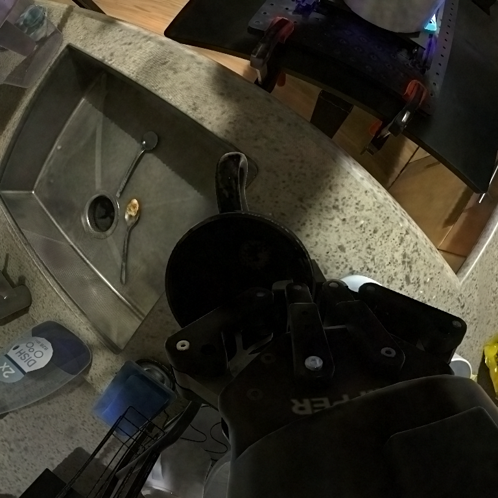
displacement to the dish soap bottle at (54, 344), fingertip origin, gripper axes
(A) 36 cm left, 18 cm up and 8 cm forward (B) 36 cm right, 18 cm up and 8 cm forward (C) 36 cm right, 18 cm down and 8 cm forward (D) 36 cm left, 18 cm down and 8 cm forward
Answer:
D
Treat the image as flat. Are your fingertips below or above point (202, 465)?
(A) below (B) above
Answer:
B
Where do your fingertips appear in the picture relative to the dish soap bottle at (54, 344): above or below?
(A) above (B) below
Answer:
A
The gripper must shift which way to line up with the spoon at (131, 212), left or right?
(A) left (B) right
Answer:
A
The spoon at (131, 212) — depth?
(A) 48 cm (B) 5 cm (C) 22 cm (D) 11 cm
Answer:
A
